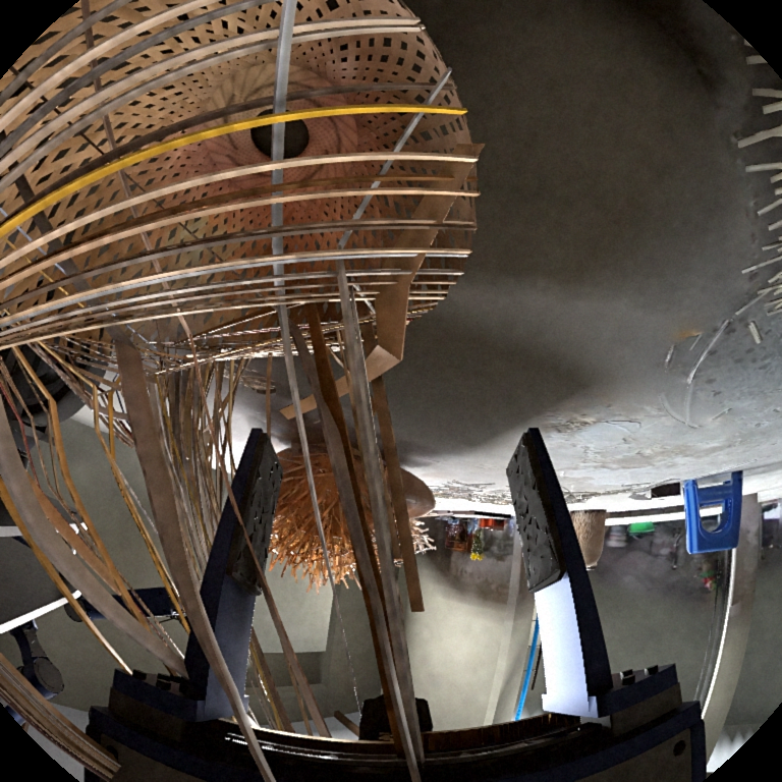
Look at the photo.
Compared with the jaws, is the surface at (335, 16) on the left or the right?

left

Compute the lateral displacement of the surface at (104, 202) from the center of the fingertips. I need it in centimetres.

17.2 left

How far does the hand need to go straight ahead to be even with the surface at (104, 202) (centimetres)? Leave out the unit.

10.3

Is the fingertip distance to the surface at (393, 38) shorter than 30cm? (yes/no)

Yes.

